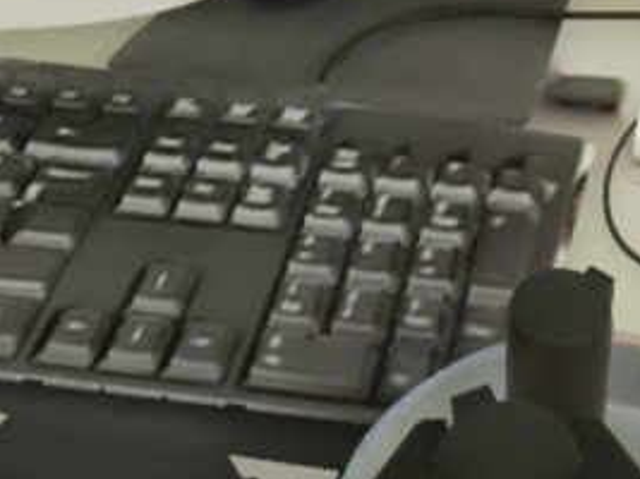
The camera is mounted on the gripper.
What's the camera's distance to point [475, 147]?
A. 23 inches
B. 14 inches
B
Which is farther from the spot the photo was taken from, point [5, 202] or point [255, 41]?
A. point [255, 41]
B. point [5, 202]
A
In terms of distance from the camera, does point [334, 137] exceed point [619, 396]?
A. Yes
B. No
A
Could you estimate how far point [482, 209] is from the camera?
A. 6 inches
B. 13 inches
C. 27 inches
B
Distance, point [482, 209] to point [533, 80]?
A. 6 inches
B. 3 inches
B
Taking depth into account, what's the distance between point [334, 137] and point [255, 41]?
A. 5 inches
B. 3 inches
B
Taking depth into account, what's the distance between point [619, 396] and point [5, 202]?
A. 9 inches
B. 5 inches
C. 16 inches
A
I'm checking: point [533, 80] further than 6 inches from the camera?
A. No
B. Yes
B
